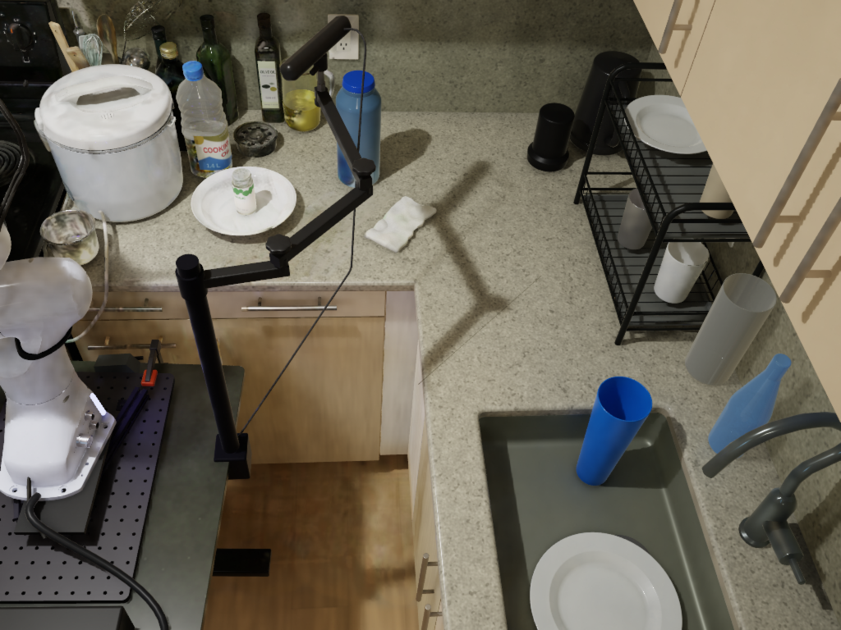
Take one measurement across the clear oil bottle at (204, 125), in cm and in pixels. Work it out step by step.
Real size ≈ 10.2 cm
Endpoints: (181, 130), (227, 121)
Size in pixels = √((227 - 181)² + (130 - 121)²) = 47 px
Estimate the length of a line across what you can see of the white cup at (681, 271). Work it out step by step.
Real size ≈ 7.5 cm
Endpoints: (661, 264), (698, 277)
Size in pixels = √((698 - 661)² + (277 - 264)²) = 39 px
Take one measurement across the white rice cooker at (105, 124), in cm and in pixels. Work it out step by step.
Real size ≈ 33.2 cm
Endpoints: (97, 65), (118, 222)
Size in pixels = √((118 - 97)² + (222 - 65)²) = 158 px
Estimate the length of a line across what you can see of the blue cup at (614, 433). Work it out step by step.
Real size ≈ 8.0 cm
Endpoints: (589, 421), (631, 442)
Size in pixels = √((631 - 589)² + (442 - 421)²) = 47 px
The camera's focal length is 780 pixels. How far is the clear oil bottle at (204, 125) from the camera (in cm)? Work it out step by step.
Distance from the camera = focal length · real size / size in pixels = 780 · 10.2 / 47 = 169.3 cm
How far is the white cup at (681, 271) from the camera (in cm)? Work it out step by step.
Distance from the camera = focal length · real size / size in pixels = 780 · 7.5 / 39 = 150.0 cm
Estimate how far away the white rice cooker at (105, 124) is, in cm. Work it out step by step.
Distance from the camera = focal length · real size / size in pixels = 780 · 33.2 / 158 = 163.9 cm
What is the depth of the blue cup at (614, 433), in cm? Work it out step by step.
Distance from the camera = focal length · real size / size in pixels = 780 · 8.0 / 47 = 132.8 cm
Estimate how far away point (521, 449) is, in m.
1.55
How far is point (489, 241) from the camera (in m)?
1.75
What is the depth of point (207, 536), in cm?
135.4
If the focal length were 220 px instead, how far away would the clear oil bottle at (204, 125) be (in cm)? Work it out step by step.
Distance from the camera = focal length · real size / size in pixels = 220 · 10.2 / 47 = 47.7 cm
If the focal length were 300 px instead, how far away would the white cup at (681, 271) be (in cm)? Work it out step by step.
Distance from the camera = focal length · real size / size in pixels = 300 · 7.5 / 39 = 57.7 cm
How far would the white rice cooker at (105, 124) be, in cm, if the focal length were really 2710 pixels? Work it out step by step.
Distance from the camera = focal length · real size / size in pixels = 2710 · 33.2 / 158 = 569.4 cm
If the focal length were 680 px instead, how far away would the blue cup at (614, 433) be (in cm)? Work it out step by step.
Distance from the camera = focal length · real size / size in pixels = 680 · 8.0 / 47 = 115.7 cm
